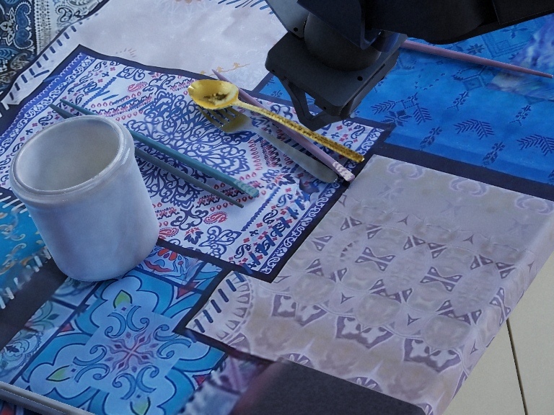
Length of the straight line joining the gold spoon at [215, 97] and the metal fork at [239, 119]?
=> 0.03 m
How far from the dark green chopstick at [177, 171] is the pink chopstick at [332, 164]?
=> 0.13 m
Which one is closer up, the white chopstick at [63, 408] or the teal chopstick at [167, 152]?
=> the white chopstick
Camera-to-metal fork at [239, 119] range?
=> 1.29 m
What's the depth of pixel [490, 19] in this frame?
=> 0.99 m
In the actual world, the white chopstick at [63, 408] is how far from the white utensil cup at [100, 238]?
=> 0.14 m
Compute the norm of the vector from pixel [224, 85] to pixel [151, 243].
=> 0.18 m
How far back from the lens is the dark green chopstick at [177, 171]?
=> 1.25 m
